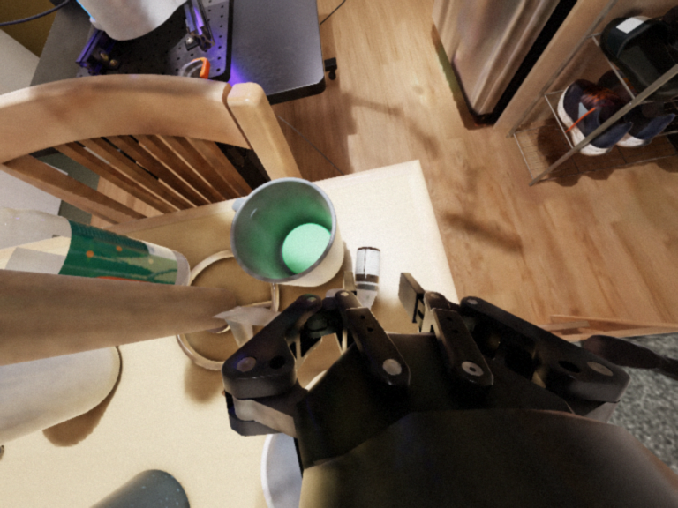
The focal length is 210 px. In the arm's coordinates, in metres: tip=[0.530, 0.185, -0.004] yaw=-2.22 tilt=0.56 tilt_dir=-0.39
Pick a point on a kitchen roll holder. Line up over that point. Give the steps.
Kitchen roll holder: pixel (201, 361)
Spot straight below the gripper: (374, 287)
Offset right in the picture: about -0.189 m
Offset up in the picture: about -0.080 m
Picture right, in the arm's axes = (cos(yaw), sin(yaw)) = (cos(-2.22), sin(-2.22)) = (-0.605, -0.797)
Picture up, in the arm's axes = (-sin(yaw), cos(yaw)) = (0.797, -0.605)
Move = offset right * picture right + offset up * picture up = -0.189 * (-0.605, -0.797) + (-0.080) * (0.797, -0.605) = (0.051, 0.199) m
New position = tip + move = (0.530, 0.185) + (0.051, 0.199) = (0.581, 0.384) m
Distance to move = sqrt(0.051^2 + 0.199^2) = 0.205 m
Lined up to begin with (within 0.02 m)? 0.205 >= 0.02, so no
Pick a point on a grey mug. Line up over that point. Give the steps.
Grey mug: pixel (258, 257)
Spot straight below the gripper: (374, 287)
Offset right in the picture: about -0.107 m
Offset up in the picture: about 0.023 m
Picture right, in the arm's axes = (cos(yaw), sin(yaw)) = (cos(-2.22), sin(-2.22)) = (-0.605, -0.797)
Picture up, in the arm's axes = (-sin(yaw), cos(yaw)) = (0.797, -0.605)
Move = offset right * picture right + offset up * picture up = -0.107 * (-0.605, -0.797) + 0.023 * (0.797, -0.605) = (0.083, 0.071) m
New position = tip + move = (0.530, 0.185) + (0.083, 0.071) = (0.613, 0.256) m
Distance to move = sqrt(0.083^2 + 0.071^2) = 0.109 m
Lined up to begin with (within 0.02 m)? 0.109 >= 0.02, so no
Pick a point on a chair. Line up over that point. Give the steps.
Chair: pixel (56, 108)
Spot straight below the gripper: (374, 287)
Offset right in the picture: about -0.376 m
Offset up in the picture: about 0.206 m
Picture right, in the arm's axes = (cos(yaw), sin(yaw)) = (cos(-2.22), sin(-2.22)) = (-0.605, -0.797)
Picture up, in the arm's axes = (-sin(yaw), cos(yaw)) = (0.797, -0.605)
Move = offset right * picture right + offset up * picture up = -0.376 * (-0.605, -0.797) + 0.206 * (0.797, -0.605) = (0.392, 0.175) m
New position = tip + move = (0.530, 0.185) + (0.392, 0.175) = (0.922, 0.360) m
Distance to move = sqrt(0.392^2 + 0.175^2) = 0.429 m
Lined up to begin with (within 0.02 m)? 0.429 >= 0.02, so no
